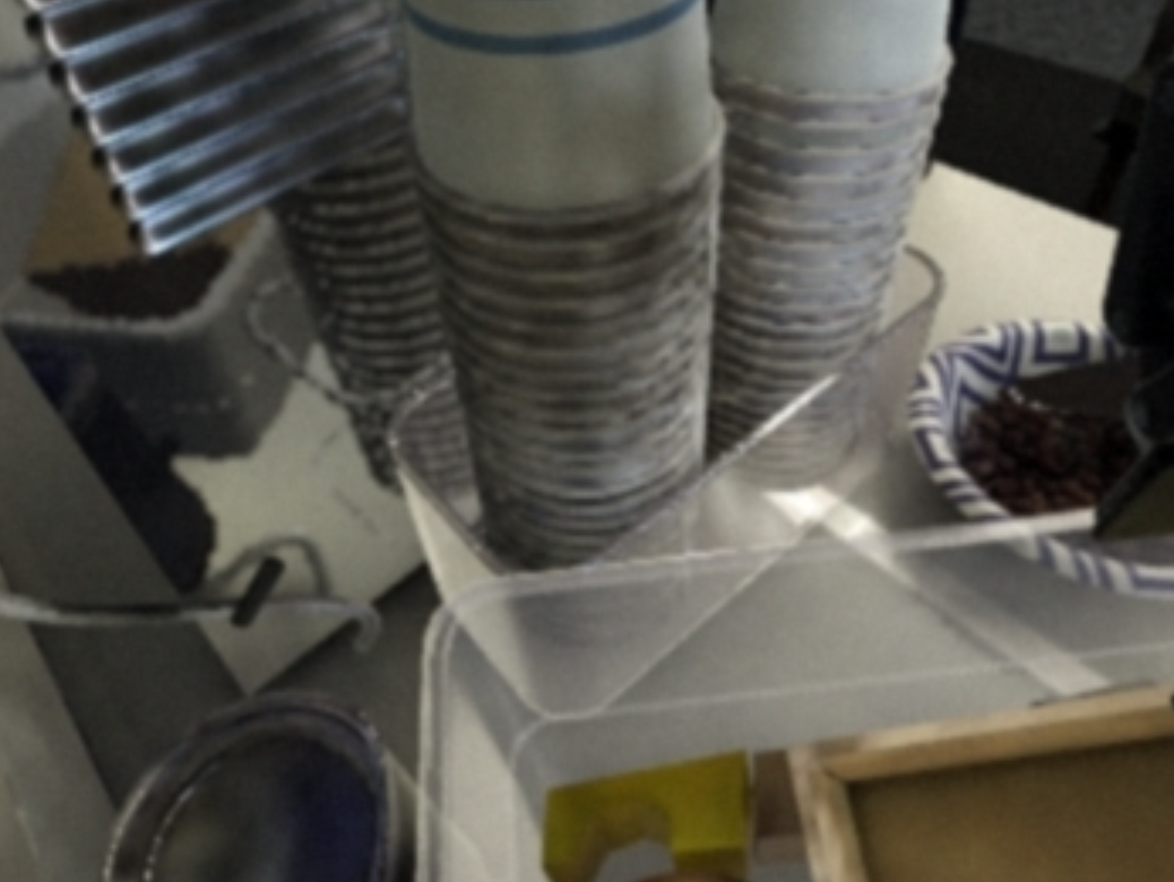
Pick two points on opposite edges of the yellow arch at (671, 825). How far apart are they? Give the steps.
Physical size ≈ 6.9 cm
Endpoints: (543, 843), (752, 814)
Apparent size = √((752 - 543)² + (843 - 814)²) = 211 px
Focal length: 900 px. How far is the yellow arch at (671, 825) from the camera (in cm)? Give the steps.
Distance from the camera = focal length · physical size / apparent size = 900 · 6.9 / 211 = 29.4 cm
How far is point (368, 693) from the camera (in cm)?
36.5
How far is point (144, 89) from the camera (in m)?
0.232
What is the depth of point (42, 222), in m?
0.226
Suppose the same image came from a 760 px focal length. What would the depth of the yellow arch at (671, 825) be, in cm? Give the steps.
Distance from the camera = focal length · physical size / apparent size = 760 · 6.9 / 211 = 24.9 cm
